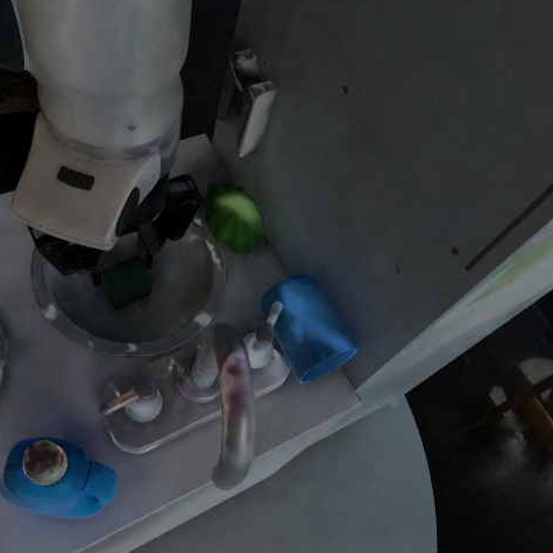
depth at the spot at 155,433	0.477 m
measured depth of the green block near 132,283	0.574 m
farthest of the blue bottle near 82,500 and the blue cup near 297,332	The blue cup
